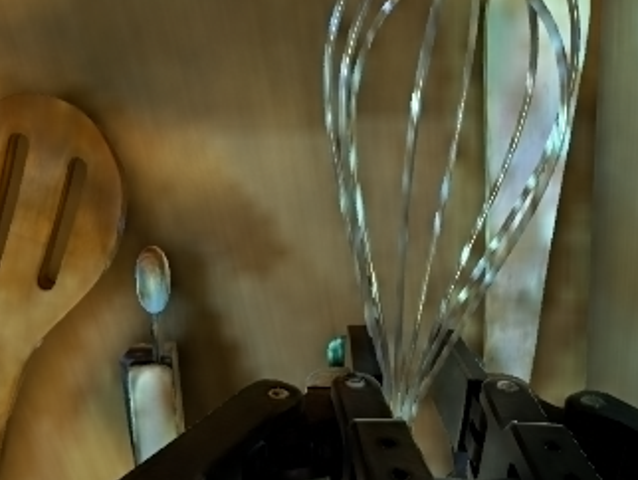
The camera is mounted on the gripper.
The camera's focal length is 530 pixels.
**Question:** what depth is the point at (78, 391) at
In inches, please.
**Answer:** 8.2

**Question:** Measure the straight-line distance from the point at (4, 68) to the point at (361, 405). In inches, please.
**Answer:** 6.2

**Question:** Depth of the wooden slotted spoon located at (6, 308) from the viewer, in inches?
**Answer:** 7.2

